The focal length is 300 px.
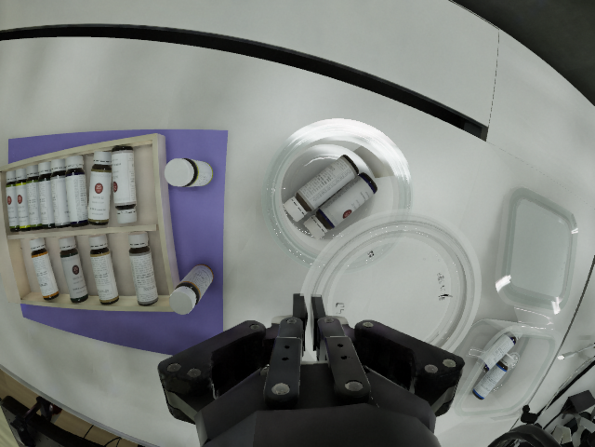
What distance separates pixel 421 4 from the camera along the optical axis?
27.2 cm

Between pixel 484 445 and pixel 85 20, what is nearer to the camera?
pixel 85 20

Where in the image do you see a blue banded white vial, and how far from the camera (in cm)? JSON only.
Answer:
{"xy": [344, 205], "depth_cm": 27.8}

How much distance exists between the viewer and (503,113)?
0.976ft

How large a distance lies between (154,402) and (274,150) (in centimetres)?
36.8

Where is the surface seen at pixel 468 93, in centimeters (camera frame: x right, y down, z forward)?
(20.2, -15.4, 29.2)

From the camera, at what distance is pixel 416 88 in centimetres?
28.8

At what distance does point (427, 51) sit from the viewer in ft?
0.925

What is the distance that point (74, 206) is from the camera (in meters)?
0.261

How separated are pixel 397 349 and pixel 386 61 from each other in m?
0.287

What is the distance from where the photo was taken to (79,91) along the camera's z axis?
266 mm

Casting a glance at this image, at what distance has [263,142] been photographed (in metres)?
0.290

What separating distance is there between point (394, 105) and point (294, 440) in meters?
0.313

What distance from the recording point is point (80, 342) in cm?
31.2

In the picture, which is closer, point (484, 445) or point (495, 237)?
point (495, 237)

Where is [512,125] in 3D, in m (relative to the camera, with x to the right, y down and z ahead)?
(0.276, -0.126, 0.300)

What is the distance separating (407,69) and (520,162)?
19.2cm

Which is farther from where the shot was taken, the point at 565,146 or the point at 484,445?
the point at 484,445
